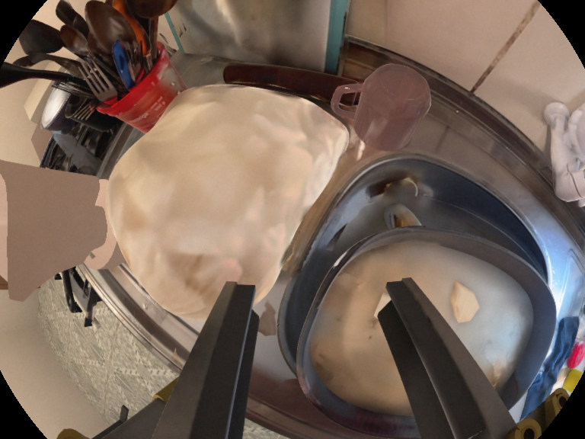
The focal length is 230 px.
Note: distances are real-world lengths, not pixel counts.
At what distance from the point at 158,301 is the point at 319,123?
18.1cm

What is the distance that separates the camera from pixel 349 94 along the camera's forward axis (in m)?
0.234

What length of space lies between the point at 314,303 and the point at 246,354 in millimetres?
138

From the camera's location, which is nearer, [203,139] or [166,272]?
[166,272]

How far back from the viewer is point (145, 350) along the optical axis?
1192 mm

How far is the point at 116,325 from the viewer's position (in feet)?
4.085

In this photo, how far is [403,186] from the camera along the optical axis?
33.2 centimetres

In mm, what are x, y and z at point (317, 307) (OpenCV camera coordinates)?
(23, 81, 197)

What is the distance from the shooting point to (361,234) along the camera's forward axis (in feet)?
1.163

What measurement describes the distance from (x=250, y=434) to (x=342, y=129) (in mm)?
1780

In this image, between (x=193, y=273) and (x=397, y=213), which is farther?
(x=397, y=213)

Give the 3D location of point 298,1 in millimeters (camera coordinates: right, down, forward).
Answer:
(7, -236, 164)

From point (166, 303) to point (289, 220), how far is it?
0.101m

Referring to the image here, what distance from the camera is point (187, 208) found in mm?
112

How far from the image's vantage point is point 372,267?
235mm

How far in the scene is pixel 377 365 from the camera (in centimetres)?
21.7

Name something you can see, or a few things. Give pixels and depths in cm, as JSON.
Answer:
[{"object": "pale beige angular chunk", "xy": [465, 310], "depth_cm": 19.9}, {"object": "pink mug", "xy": [381, 107], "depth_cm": 19.0}]

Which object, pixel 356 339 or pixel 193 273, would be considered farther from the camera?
pixel 356 339
